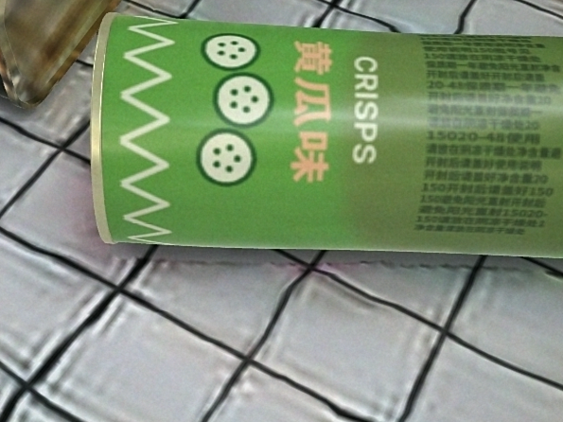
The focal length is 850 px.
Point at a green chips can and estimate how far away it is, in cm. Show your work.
Pixel: (166, 167)
Edge pixels: (351, 249), (358, 30)
Span in the image = √((358 − 351)² + (249 − 30)²) = 219 px
Real span ≈ 6.1 cm
Depth = focal length × real span ÷ span in the image = 850 × 6.1 ÷ 219 = 23.7 cm
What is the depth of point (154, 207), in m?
0.230
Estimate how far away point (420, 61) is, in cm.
22.6
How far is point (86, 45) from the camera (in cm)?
32.0
